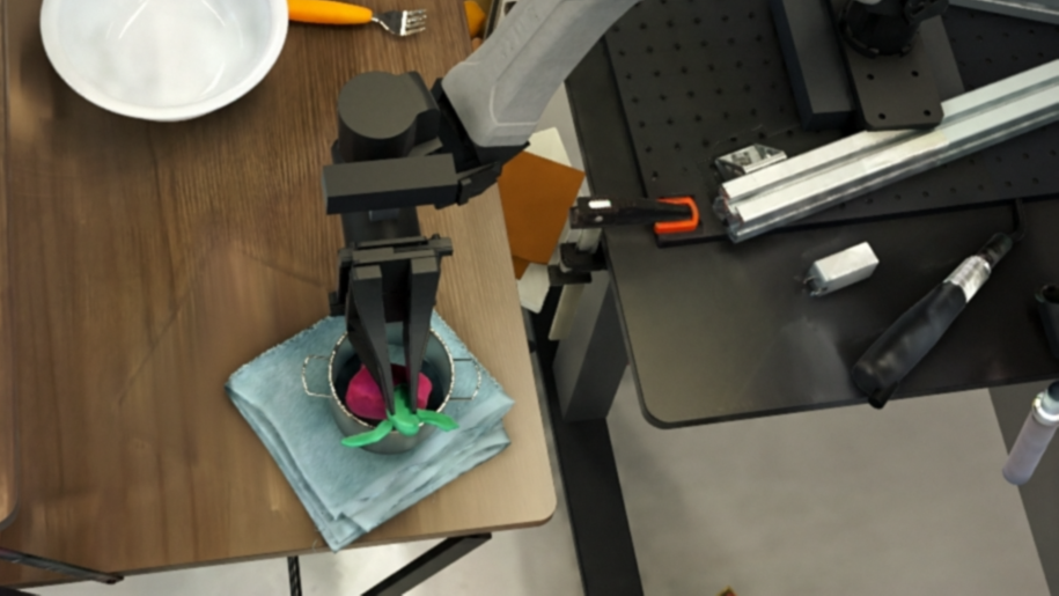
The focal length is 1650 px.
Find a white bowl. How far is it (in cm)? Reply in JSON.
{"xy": [117, 43], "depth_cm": 146.5}
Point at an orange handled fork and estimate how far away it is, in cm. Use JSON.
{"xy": [295, 4], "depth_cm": 148.4}
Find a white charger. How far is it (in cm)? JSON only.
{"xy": [824, 280], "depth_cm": 134.9}
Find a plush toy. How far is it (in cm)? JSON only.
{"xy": [369, 406], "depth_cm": 121.1}
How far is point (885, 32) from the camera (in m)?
1.388
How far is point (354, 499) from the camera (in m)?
1.275
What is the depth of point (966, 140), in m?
1.403
